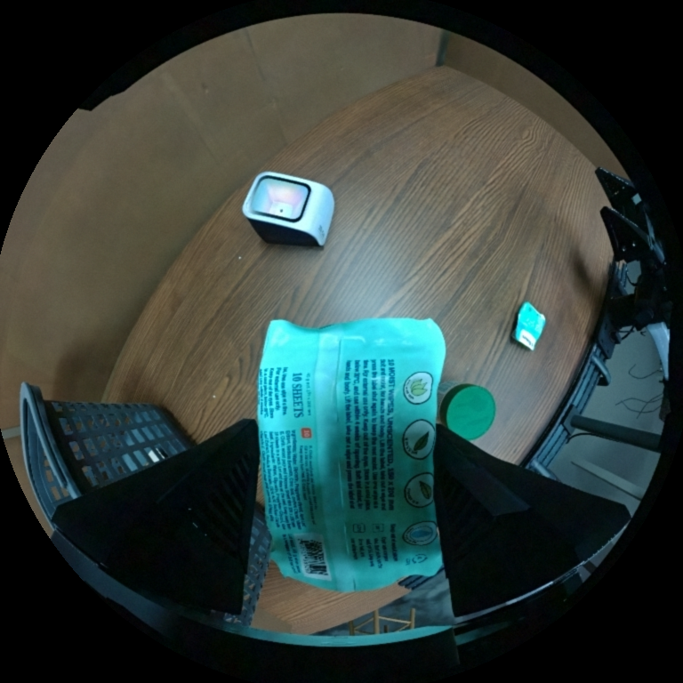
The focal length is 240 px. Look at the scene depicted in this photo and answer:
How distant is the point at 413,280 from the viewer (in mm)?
347

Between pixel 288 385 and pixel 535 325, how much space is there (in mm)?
395

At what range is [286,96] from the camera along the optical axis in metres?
0.271

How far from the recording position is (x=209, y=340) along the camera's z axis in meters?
0.370

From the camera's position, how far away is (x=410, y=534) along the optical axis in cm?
7.0

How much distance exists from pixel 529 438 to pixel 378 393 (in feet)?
1.373

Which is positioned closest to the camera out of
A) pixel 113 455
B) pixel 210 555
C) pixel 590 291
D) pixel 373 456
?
pixel 210 555

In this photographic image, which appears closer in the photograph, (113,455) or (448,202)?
(113,455)

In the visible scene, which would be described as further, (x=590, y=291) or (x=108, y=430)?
(x=590, y=291)

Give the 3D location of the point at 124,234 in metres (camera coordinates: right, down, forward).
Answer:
(-0.344, -0.169, 0.247)

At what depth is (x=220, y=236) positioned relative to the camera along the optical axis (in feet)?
1.258

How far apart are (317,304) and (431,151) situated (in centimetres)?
39.2

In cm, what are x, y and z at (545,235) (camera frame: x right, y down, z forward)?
(40.6, -21.1, 32.9)

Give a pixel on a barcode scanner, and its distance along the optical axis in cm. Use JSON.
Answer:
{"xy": [297, 214], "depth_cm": 31.5}

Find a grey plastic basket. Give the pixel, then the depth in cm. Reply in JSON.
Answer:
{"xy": [155, 422], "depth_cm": 30.1}

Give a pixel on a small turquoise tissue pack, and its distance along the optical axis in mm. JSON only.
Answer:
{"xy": [532, 327], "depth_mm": 300}

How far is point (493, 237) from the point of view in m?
0.339

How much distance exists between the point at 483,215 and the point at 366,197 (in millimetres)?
213

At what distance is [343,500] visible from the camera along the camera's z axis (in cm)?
7.6

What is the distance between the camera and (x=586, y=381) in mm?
284
